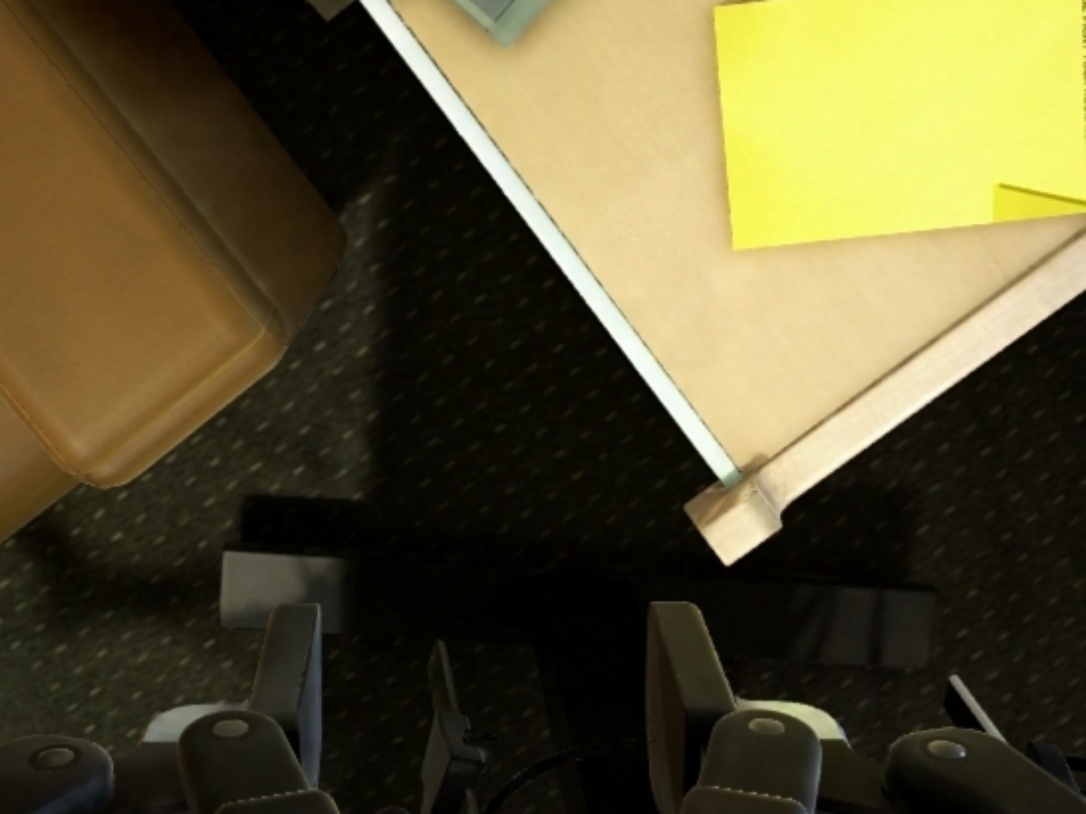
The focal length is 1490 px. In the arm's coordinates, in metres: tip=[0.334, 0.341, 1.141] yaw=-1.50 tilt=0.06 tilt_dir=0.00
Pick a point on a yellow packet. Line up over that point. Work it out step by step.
Yellow packet: pixel (910, 132)
Spot straight below the gripper: (430, 209)
Error right in the image ≈ 0.179 m
Error up in the image ≈ 0.072 m
Image right, in the arm's axes = (cos(yaw), sin(yaw)) = (cos(-1.50), sin(-1.50)) = (0.071, -0.997)
Image up, in the arm's axes = (-sin(yaw), cos(yaw)) = (0.997, 0.071)
Move = error right * image right + error up * image up = 0.179 * (0.071, -0.997) + 0.072 * (0.997, 0.071) = (0.084, -0.173) m
New position = tip + move = (0.334, 0.341) + (0.084, -0.173) = (0.418, 0.168) m
Length of the move = sqrt(0.084^2 + (-0.173)^2) = 0.192 m
Lined up before moving (within 0.02 m)? 0.192 >= 0.02, so no
